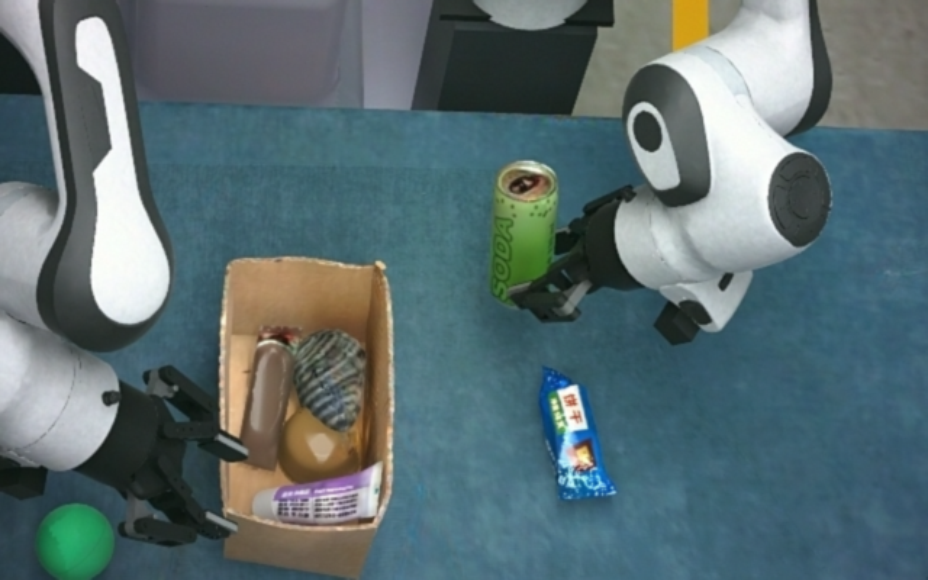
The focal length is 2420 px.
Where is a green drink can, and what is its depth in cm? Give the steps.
Pixel: (528, 181)
Opposite edges: (491, 233), (555, 237)
Apparent size = sqrt((555 - 491)**2 + (237 - 233)**2) = 64 px
Physical size ~ 5.4 cm
Depth = focal length * physical size / apparent size = 2420 * 5.4 / 64 = 204.2 cm
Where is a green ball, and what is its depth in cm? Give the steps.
Pixel: (84, 529)
Opposite edges: (36, 541), (114, 541)
Apparent size = 114 - 36 = 78 px
Physical size ~ 6.5 cm
Depth = focal length * physical size / apparent size = 2420 * 6.5 / 78 = 201.7 cm
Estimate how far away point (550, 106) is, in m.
2.485
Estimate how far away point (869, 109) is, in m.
3.240
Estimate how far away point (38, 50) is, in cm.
160.3
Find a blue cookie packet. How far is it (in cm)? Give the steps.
Pixel: (557, 398)
Opposite edges: (560, 372), (588, 497)
Apparent size = sqrt((588 - 560)**2 + (497 - 372)**2) = 128 px
Physical size ~ 11.9 cm
Depth = focal length * physical size / apparent size = 2420 * 11.9 / 128 = 225.0 cm
